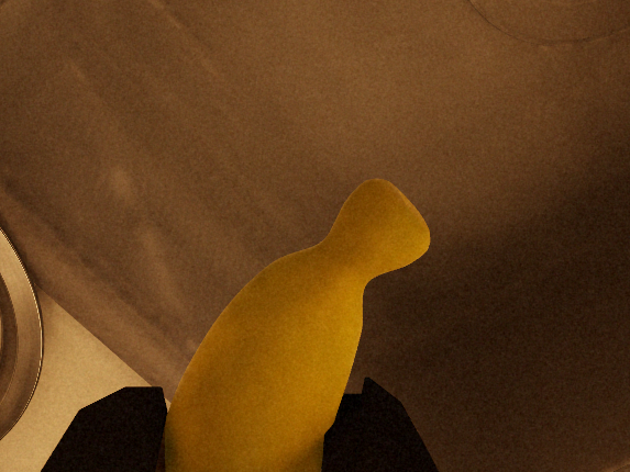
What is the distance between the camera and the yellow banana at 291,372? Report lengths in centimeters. 10.5
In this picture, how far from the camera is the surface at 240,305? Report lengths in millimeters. 107
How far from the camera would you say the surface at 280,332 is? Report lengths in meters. 0.104
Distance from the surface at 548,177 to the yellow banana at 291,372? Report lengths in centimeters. 16.4
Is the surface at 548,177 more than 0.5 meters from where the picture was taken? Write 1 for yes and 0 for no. 0
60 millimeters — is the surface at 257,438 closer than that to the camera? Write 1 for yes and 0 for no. 0
